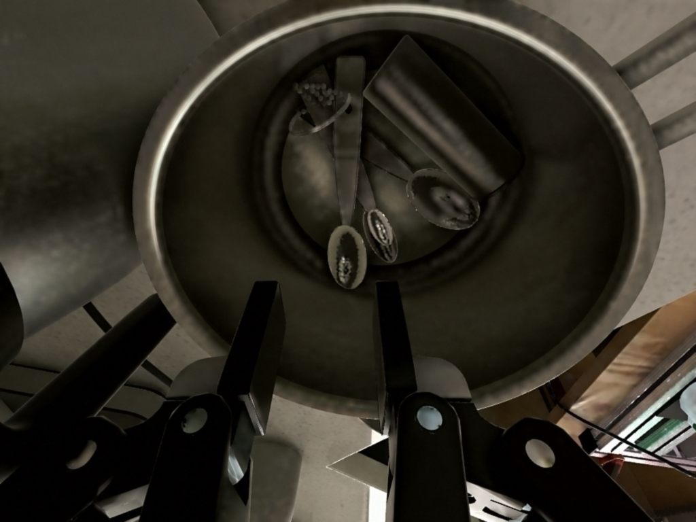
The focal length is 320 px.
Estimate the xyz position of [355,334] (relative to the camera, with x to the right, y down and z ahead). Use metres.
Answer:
(0.005, 0.047, 0.201)

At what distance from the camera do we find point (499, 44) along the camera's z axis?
0.268 ft

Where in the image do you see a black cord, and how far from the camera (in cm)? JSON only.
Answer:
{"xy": [684, 471], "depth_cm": 46.7}

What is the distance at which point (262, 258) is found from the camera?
19.5cm

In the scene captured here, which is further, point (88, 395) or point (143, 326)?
point (143, 326)

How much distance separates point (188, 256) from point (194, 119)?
0.06m

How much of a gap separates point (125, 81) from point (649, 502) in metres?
1.75

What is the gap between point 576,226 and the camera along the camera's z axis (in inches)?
4.94

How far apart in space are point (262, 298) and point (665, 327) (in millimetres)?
625

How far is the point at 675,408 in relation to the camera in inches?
19.75

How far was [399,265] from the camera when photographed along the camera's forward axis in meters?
0.23

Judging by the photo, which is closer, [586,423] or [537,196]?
[537,196]

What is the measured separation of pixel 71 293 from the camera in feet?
0.34

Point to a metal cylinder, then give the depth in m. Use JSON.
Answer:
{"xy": [410, 71], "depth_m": 0.135}

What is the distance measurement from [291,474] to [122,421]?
0.684ft

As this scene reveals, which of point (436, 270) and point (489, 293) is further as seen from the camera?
point (436, 270)

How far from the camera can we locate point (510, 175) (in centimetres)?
15.5

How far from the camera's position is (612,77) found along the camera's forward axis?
0.230 ft

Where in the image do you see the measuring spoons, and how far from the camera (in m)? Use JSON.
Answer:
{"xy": [327, 110], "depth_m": 0.171}

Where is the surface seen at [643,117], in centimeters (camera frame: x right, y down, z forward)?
(6.9, -3.4, 7.4)
